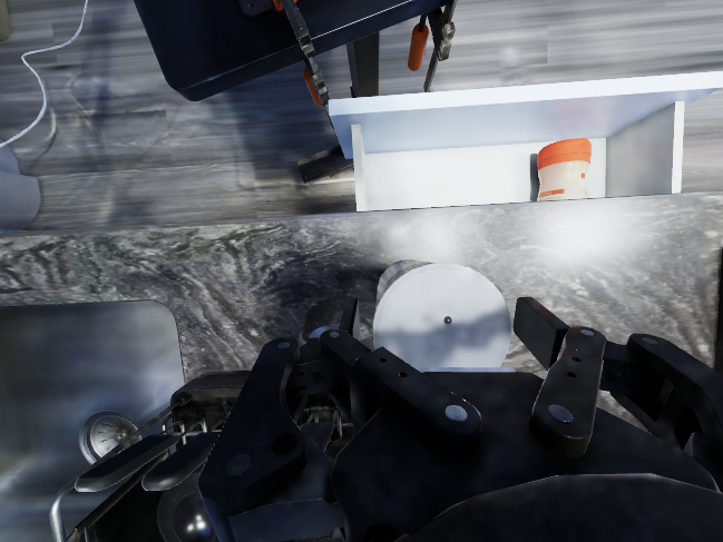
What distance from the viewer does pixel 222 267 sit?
344 millimetres

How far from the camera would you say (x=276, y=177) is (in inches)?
47.87

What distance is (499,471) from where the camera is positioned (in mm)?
58

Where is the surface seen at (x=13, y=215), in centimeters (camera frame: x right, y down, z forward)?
(-140.5, -22.1, 122.9)

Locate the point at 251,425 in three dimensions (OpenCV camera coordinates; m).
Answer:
(-0.028, 0.040, 0.072)

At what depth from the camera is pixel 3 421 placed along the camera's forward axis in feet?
1.775

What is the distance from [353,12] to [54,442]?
87.2 centimetres

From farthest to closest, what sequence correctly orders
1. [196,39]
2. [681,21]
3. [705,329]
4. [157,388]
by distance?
[681,21] → [157,388] → [196,39] → [705,329]

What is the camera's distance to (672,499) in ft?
0.095

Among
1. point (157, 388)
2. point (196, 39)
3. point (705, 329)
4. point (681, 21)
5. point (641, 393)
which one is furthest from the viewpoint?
point (681, 21)

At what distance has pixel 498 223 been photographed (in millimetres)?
318

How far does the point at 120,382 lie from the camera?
0.522 meters

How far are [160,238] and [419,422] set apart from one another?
1.256ft

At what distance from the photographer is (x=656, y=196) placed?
0.995 feet

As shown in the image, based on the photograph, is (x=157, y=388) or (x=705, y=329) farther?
(x=157, y=388)

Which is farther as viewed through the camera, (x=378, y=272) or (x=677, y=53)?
(x=677, y=53)

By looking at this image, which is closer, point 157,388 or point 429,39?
point 157,388

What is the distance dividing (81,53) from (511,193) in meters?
1.768

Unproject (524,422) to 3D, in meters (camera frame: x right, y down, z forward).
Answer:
(0.043, 0.040, 0.069)

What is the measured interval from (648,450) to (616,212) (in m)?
0.352

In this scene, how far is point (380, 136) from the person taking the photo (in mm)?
437

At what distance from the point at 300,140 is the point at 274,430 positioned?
4.226 feet
